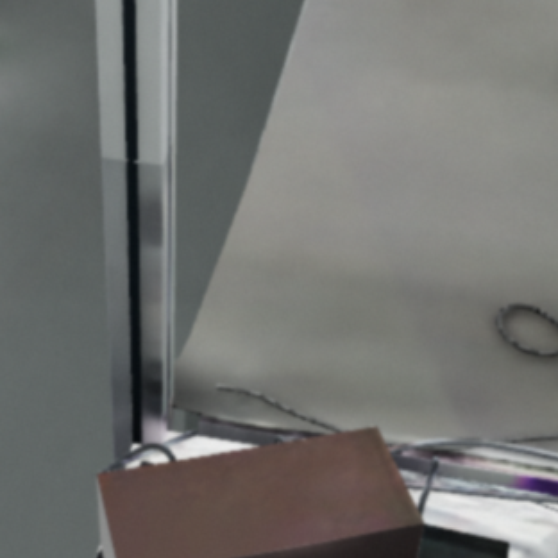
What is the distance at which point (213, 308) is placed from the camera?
1010 millimetres

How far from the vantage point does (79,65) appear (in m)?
2.830

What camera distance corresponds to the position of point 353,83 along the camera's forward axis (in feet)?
4.352

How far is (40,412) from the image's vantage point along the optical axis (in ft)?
6.294

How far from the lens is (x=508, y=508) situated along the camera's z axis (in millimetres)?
872

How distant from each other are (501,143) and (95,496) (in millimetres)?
885

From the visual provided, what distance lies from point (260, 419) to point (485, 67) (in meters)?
0.632

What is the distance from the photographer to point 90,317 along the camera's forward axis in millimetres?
2112

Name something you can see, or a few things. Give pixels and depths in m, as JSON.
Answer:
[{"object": "carton", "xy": [160, 533], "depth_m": 0.684}]

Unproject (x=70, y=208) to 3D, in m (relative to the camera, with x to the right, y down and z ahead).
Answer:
(-0.427, -0.145, 2.369)

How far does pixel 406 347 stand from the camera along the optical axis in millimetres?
988

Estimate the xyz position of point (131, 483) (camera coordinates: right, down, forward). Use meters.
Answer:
(-0.091, 0.125, 0.712)

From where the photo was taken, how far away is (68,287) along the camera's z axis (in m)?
2.175
